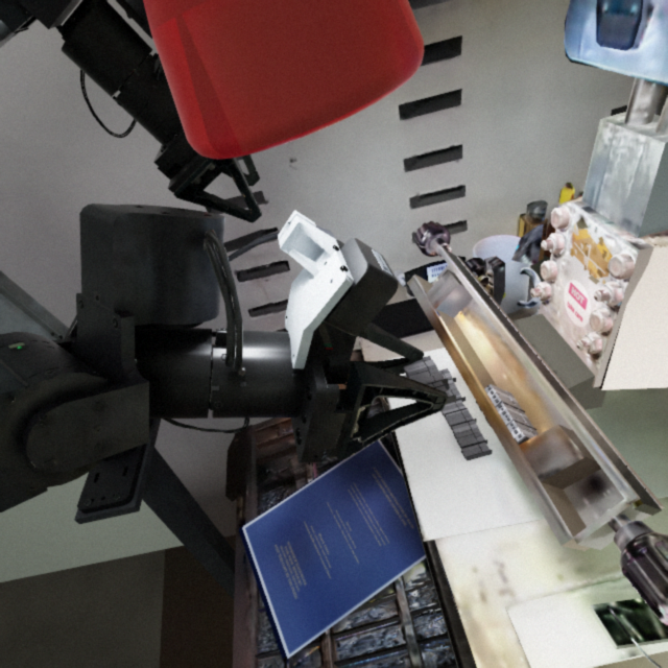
**Question:** Depth of the point at (497,640) from the viewer? Reply in plain English.
**Answer:** The distance from the camera to the point at (497,640) is 30.8 cm.

**Question:** camera to the long metal trough at (578,451) distance pls
Reply in plain English.
**Answer:** Looking through the camera, the long metal trough at (578,451) is about 23.7 cm away.

**Question:** The point at (587,251) from the blue paper booklet at (356,548), distance? Reply in plain English.
**Answer:** The direct distance between the point at (587,251) and the blue paper booklet at (356,548) works out to 56.3 cm.

**Question:** From the camera's viewpoint, is the blue paper booklet at (356,548) closer in than the point at (61,464)?
**Answer:** No

**Question:** Can you tell me whether the point at (436,308) or the point at (587,251) is closer to the camera? Reply in plain English.
**Answer:** From the camera's viewpoint, the closer of the point at (436,308) and the point at (587,251) is the point at (587,251).

**Question:** the depth at the point at (380,282)? Reply in plain English.
**Answer:** Relative to the camera, the point at (380,282) sits at a depth of 24.0 cm.

